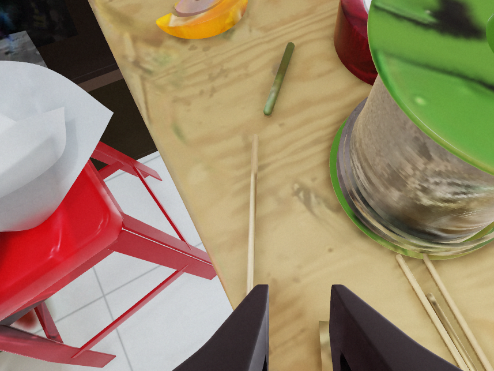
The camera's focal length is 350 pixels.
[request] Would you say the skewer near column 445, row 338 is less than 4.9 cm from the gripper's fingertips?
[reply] No
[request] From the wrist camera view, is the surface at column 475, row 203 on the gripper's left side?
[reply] No
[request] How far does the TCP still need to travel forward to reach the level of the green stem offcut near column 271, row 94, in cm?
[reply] 14.4 cm
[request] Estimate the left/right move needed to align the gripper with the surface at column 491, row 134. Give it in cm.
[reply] 5.2 cm right
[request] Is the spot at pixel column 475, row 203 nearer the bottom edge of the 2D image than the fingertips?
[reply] No
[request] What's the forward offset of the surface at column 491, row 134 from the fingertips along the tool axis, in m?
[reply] 0.021 m
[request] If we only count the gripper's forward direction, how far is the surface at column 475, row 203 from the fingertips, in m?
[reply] 0.046 m
